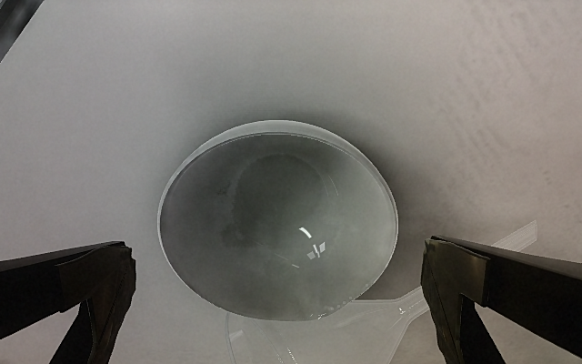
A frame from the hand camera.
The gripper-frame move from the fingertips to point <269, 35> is 0 centimetres to the left, 6 centimetres up and 3 centimetres forward.
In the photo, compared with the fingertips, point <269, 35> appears higher.
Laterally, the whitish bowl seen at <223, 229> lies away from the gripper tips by 2 centimetres to the left.
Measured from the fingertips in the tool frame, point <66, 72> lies 6 centimetres to the left, 5 centimetres up and 3 centimetres forward.
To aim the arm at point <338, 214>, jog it 2 centimetres to the right and 0 centimetres up.
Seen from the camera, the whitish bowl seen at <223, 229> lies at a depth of 14 centimetres.
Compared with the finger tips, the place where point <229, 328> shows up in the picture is lower.
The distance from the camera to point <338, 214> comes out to 14 centimetres.
